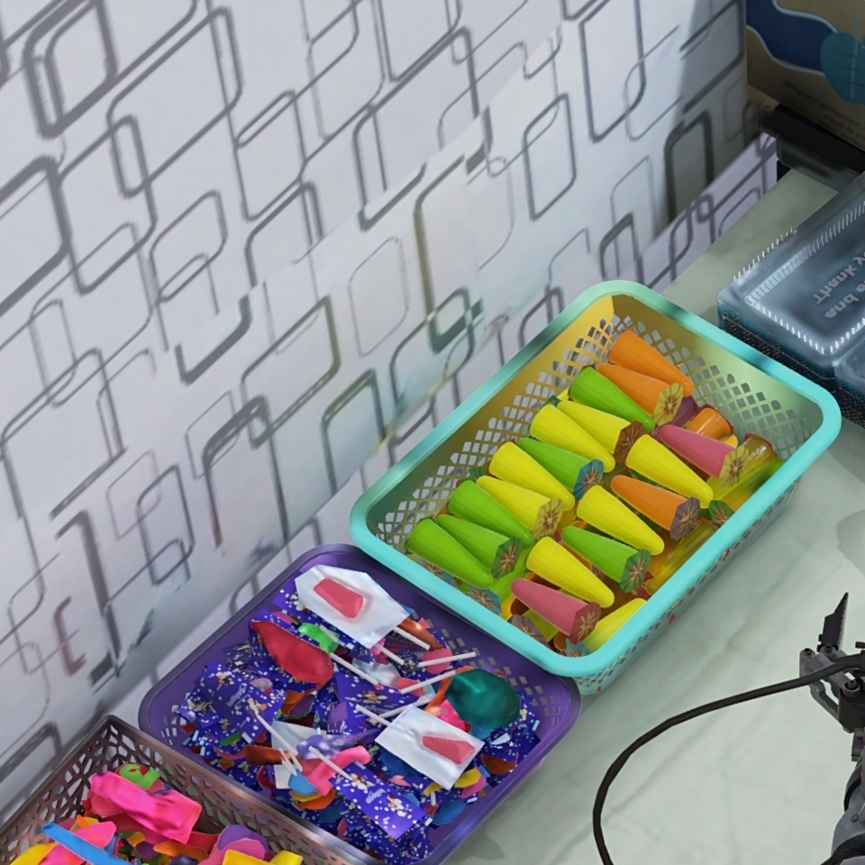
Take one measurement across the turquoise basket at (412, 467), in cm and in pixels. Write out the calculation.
True span ≈ 22.7 cm
Opposite edges: (495, 372), (709, 583)
Span in the image = √((709 − 495)² + (583 − 372)²) = 301 px
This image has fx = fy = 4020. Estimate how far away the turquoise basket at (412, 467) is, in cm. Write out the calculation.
Depth = focal length × true span ÷ span in the image = 4020 × 22.7 ÷ 301 = 303.2 cm
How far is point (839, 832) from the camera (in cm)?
241.3
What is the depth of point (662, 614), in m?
2.885
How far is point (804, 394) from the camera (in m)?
2.946
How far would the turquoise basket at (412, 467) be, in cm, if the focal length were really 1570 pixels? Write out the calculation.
Depth = focal length × true span ÷ span in the image = 1570 × 22.7 ÷ 301 = 118.4 cm
